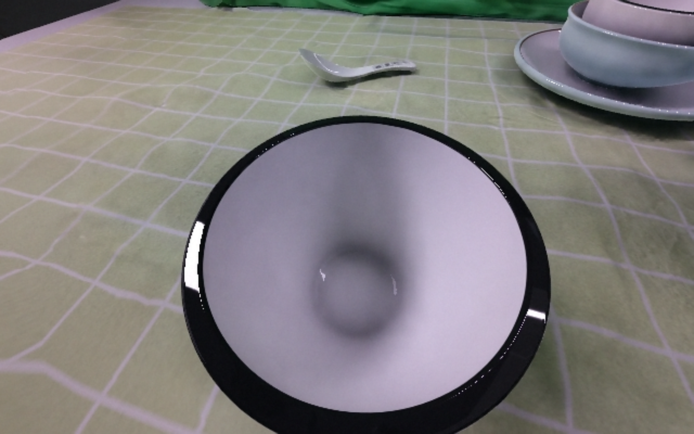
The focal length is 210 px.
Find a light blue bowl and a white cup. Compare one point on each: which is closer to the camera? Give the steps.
Light blue bowl: at (602, 54), depth ≈ 16.9 cm
White cup: at (364, 253), depth ≈ 11.4 cm
Comparison: 11.4 < 16.9
Answer: white cup
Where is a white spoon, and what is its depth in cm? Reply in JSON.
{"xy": [342, 73], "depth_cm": 23.6}
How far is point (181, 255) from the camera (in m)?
0.123
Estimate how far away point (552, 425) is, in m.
0.081
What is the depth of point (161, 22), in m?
0.359
